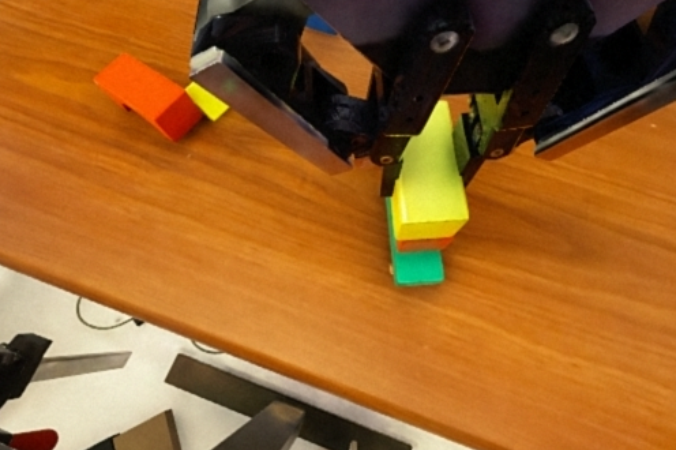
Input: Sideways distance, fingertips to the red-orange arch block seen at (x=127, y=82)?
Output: left 18.9 centimetres
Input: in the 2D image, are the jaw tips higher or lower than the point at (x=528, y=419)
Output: higher
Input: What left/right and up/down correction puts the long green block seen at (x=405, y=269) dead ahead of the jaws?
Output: left 0.3 centimetres; down 3.7 centimetres
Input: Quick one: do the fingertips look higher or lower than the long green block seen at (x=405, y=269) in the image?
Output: higher
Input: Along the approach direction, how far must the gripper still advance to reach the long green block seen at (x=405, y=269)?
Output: 4.9 centimetres
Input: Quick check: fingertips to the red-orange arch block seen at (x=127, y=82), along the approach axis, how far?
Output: 3.4 centimetres
